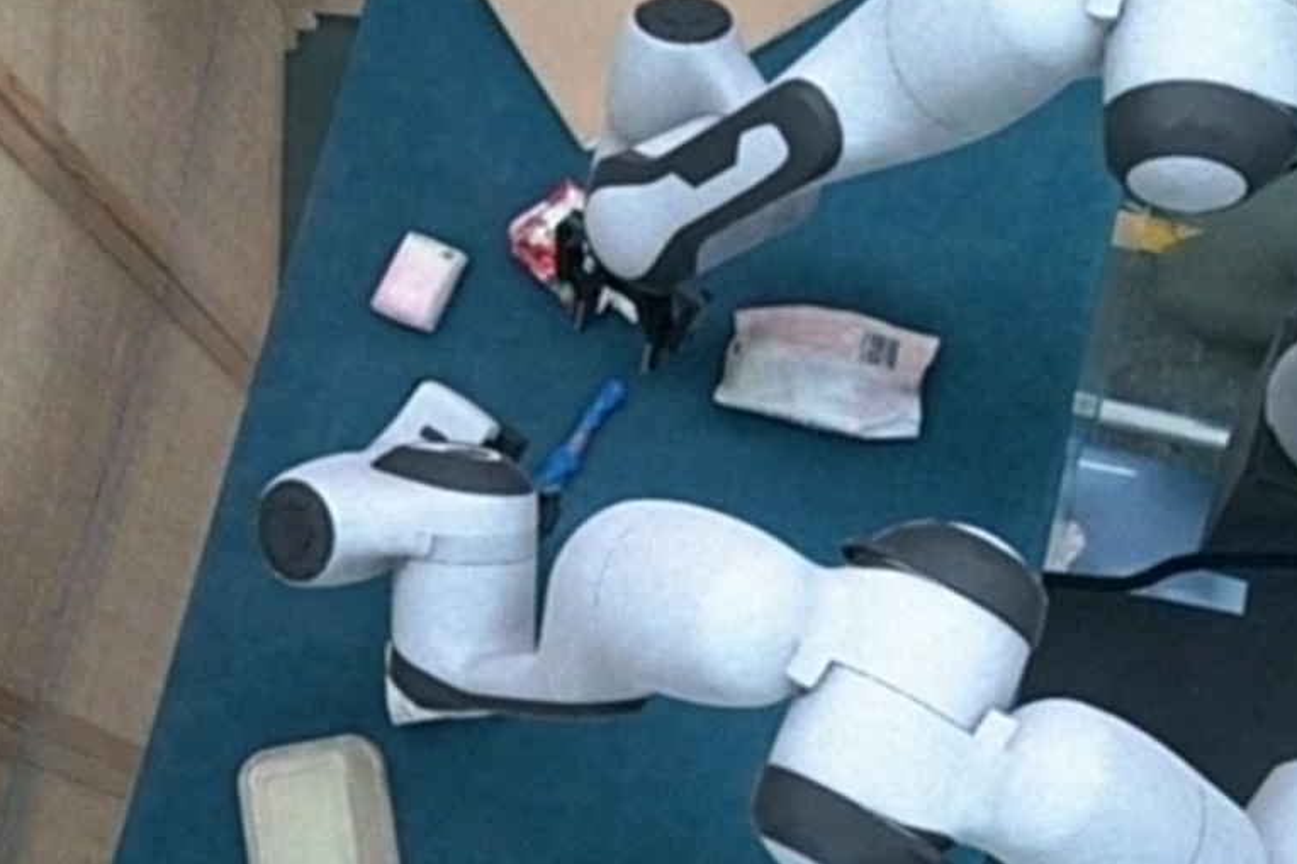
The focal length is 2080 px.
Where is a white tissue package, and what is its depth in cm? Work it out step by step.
Location: (854, 353)
Opposite edges: (729, 346), (919, 391)
Size in the image = √((919 − 729)² + (391 − 346)²) = 195 px
Actual size ≈ 16.8 cm
Distance = focal length × actual size ÷ size in the image = 2080 × 16.8 ÷ 195 = 179.2 cm
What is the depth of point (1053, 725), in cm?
112.2
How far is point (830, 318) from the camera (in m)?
1.770
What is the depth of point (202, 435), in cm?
236.7
